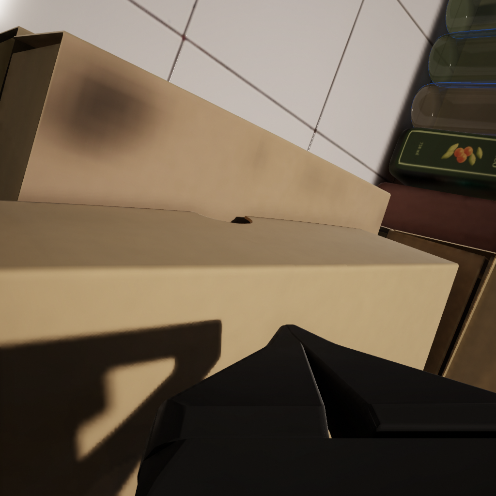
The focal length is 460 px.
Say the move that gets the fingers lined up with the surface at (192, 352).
Left: 28 millimetres, then down: 7 millimetres.
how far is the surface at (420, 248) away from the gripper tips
~201 millimetres.
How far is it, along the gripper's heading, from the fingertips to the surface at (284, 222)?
~112 millimetres.
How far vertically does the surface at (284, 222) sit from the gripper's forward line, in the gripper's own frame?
Up: 4 millimetres.
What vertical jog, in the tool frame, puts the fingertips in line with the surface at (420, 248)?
Down: 30 millimetres.
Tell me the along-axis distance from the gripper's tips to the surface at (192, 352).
~8 millimetres.
